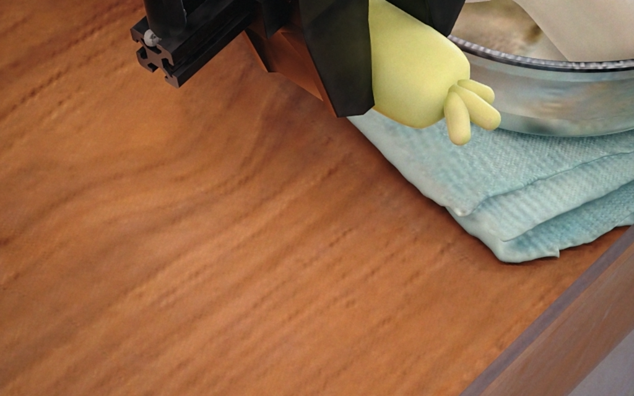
the spot at (112, 9) camera range: 52.9 centimetres
distance from camera to the spot at (101, 305): 46.2 centimetres
sensor-to-spot at (249, 216) distance: 48.2 centimetres
range to the spot at (439, 372): 45.2 centimetres
range the spot at (101, 305) to the spot at (249, 216): 4.1 centimetres
